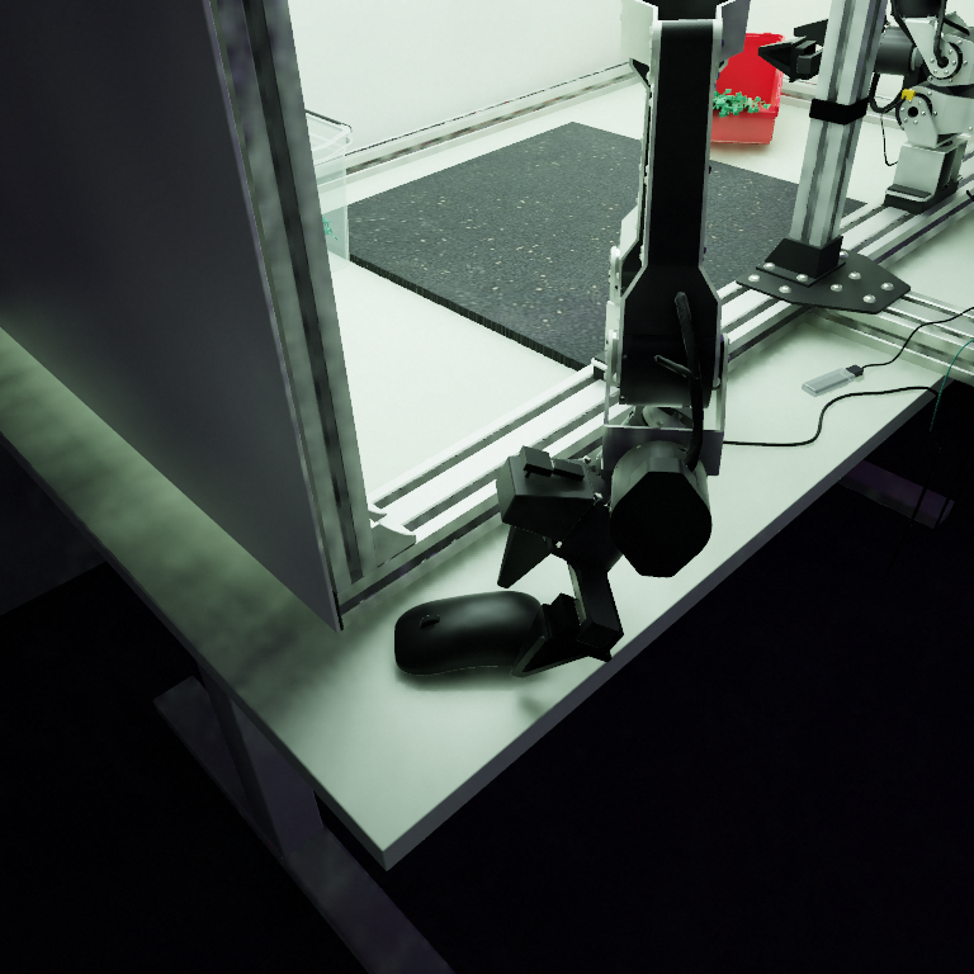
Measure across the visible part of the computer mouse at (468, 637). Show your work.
True size ≈ 5.7 cm
Edges: (463, 594), (472, 668)
Apparent size = √((472 − 463)² + (668 − 594)²) = 75 px
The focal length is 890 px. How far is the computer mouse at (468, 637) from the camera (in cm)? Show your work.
Depth = focal length × true size ÷ apparent size = 890 × 5.7 ÷ 75 = 67.6 cm
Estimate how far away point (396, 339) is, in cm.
105.0
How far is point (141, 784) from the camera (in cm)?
145.1
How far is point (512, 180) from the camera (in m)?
1.392
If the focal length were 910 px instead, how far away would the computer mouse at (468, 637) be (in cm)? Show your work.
Depth = focal length × true size ÷ apparent size = 910 × 5.7 ÷ 75 = 69.2 cm
